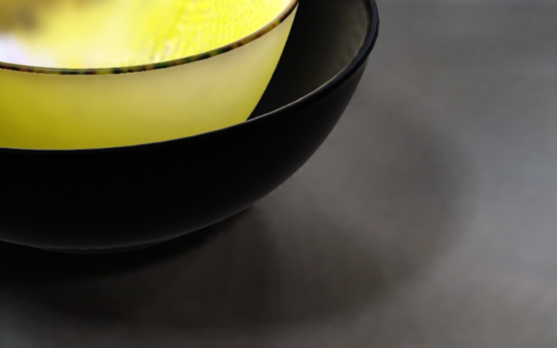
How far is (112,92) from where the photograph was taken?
0.329 meters

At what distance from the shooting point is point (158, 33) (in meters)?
0.424

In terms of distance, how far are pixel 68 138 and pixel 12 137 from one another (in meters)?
0.015

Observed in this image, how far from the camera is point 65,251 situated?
36.6 centimetres

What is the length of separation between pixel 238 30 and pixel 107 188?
0.352ft

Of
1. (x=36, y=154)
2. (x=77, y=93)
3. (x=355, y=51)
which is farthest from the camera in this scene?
(x=355, y=51)

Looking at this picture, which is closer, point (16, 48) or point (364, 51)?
point (364, 51)

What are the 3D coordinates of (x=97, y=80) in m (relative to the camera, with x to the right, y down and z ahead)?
(-0.042, -0.022, 0.326)

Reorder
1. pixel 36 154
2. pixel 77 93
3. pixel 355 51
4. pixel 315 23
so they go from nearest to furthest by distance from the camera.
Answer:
pixel 36 154 → pixel 77 93 → pixel 355 51 → pixel 315 23

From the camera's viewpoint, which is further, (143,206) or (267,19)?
(267,19)

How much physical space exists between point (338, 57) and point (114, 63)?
76 mm

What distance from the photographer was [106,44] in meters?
0.426

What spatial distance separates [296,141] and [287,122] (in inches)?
0.41

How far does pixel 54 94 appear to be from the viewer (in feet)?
1.080

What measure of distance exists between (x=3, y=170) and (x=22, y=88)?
27mm

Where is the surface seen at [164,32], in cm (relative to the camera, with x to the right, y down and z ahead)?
(-3.4, -4.2, 42.4)

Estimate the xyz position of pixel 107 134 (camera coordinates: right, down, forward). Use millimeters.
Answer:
(-41, -10, 340)

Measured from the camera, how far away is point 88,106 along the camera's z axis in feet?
1.088

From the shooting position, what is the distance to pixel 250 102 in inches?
14.35

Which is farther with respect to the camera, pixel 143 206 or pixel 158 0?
pixel 158 0

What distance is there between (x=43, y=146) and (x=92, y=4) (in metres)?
0.092

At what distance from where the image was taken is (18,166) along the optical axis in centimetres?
30.8

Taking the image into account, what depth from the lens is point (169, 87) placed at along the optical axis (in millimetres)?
333
